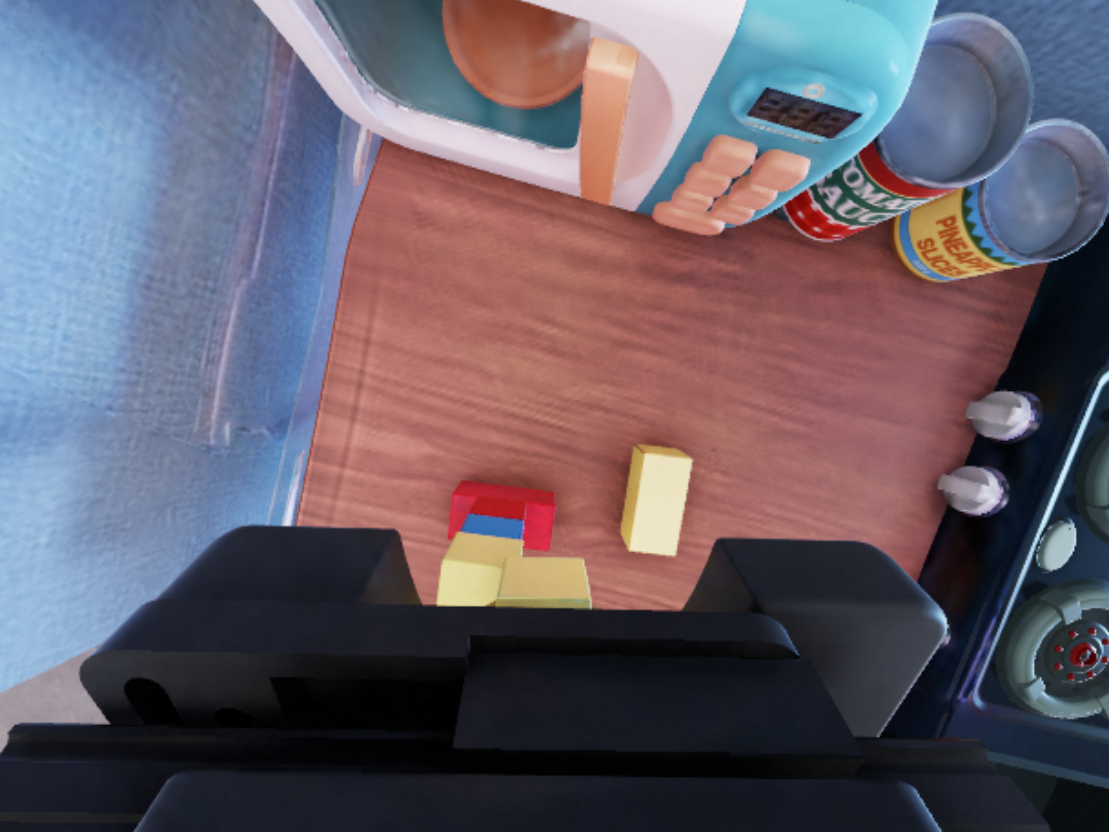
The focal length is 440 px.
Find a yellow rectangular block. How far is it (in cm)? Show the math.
Pixel: (669, 487)
Endpoints: (646, 553), (664, 448)
Apparent size = sqrt((664 - 646)^2 + (553 - 448)^2) = 107 px
Physical size: about 6.4 cm
Depth = focal length * physical size / apparent size = 440 * 6.4 / 107 = 26.3 cm
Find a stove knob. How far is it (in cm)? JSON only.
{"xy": [962, 494], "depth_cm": 27.3}
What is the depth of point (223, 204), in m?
0.334
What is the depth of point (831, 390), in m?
0.283
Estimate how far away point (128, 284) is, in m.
0.293
